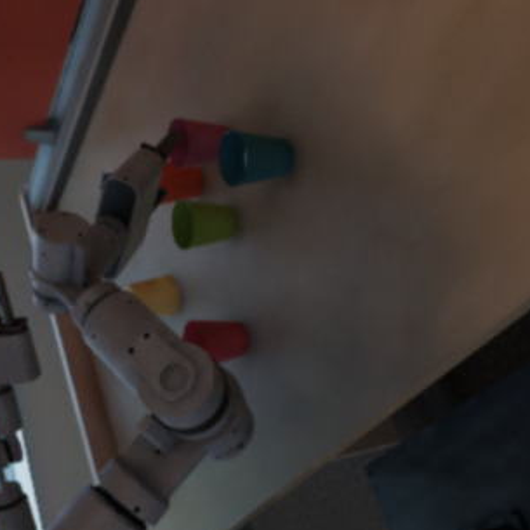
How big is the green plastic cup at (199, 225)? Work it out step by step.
Real size: about 10.4 cm
Edges: (172, 225), (238, 225)
Size in the image = 238 - 172 = 66 px
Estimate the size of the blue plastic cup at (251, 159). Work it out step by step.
Real size: about 10.3 cm
Edges: (218, 159), (293, 159)
Size in the image = 293 - 218 = 75 px
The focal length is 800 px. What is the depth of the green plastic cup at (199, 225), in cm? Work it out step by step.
Depth = focal length * real size / size in the image = 800 * 10.4 / 66 = 126.1 cm
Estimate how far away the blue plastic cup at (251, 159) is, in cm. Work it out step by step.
Depth = focal length * real size / size in the image = 800 * 10.3 / 75 = 109.9 cm
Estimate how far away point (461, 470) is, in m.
1.485
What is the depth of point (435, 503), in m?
1.552
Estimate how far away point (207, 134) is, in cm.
118.6
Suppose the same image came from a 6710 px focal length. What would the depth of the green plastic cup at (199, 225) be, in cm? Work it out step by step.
Depth = focal length * real size / size in the image = 6710 * 10.4 / 66 = 1057.3 cm
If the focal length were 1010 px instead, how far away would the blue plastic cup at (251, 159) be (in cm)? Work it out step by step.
Depth = focal length * real size / size in the image = 1010 * 10.3 / 75 = 138.7 cm
